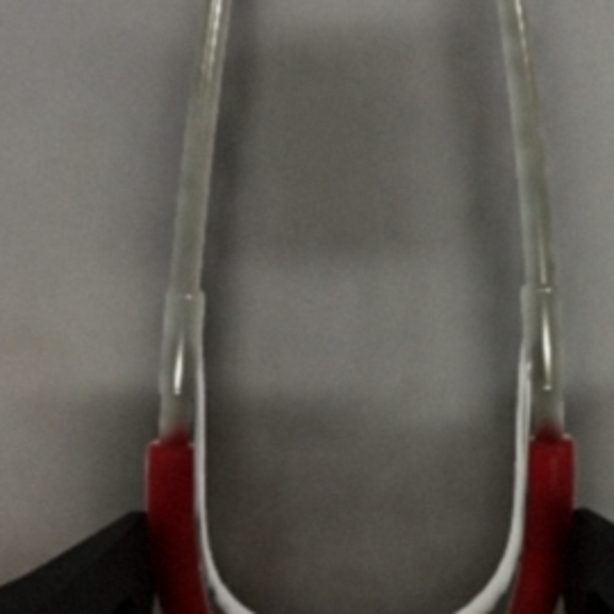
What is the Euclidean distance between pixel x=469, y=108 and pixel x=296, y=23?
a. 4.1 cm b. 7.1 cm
a
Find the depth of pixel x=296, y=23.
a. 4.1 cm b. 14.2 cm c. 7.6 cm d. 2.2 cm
b
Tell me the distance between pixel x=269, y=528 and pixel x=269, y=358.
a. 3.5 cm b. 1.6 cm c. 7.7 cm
a
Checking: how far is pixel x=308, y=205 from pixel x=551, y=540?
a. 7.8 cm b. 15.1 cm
a
